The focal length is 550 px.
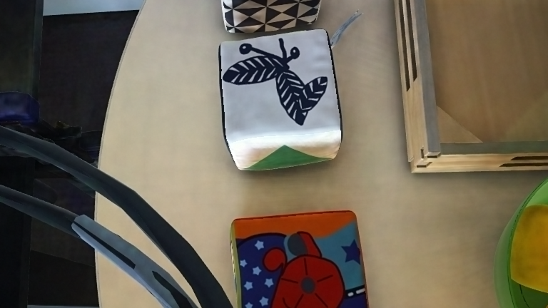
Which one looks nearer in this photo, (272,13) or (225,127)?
(225,127)

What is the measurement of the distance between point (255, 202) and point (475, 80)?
8.10 inches

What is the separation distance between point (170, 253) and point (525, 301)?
376mm

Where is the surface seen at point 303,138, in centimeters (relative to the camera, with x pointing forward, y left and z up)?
(36.5, -2.0, 1.0)

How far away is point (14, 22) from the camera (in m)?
0.543

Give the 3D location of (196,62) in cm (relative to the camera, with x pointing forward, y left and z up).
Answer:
(45.9, 6.4, 7.6)

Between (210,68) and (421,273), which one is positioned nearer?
(421,273)

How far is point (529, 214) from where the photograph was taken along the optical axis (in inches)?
13.96

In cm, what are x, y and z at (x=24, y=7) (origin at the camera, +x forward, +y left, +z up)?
(54.8, 24.7, 14.5)

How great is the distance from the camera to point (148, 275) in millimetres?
119

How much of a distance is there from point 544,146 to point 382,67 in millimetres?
140

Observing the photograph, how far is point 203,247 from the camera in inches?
16.50

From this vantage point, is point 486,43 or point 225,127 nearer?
point 225,127

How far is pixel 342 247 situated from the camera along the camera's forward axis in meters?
0.343

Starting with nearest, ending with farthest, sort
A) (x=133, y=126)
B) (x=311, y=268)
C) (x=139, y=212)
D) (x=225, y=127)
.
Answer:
(x=139, y=212) < (x=311, y=268) < (x=225, y=127) < (x=133, y=126)

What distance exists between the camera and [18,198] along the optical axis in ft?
0.511

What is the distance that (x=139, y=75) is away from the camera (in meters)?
0.455

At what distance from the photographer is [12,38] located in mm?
538

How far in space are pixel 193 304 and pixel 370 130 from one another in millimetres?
352

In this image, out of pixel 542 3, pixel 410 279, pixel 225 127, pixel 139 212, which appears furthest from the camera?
pixel 542 3

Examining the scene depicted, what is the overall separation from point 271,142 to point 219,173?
0.270 feet

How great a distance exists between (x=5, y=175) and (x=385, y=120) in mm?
341

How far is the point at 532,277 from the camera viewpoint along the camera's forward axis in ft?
1.122
